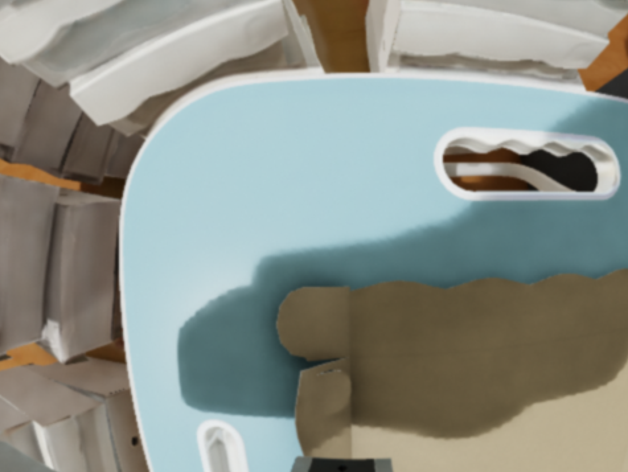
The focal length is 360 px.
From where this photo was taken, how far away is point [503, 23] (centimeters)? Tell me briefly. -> Approximately 12.9 cm.
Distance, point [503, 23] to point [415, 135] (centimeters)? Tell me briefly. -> I get 7.4 cm.
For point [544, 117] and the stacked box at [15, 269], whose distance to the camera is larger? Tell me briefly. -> The more distant is the stacked box at [15, 269].
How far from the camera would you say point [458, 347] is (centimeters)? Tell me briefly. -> That's 13.2 cm.
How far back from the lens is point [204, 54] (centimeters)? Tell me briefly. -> Approximately 15.7 cm.
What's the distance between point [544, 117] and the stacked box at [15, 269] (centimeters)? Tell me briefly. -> The distance is about 35.8 cm.
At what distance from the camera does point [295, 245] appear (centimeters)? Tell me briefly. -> The depth is 14.3 cm.
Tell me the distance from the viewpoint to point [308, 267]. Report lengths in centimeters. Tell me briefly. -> Looks like 14.2 cm.
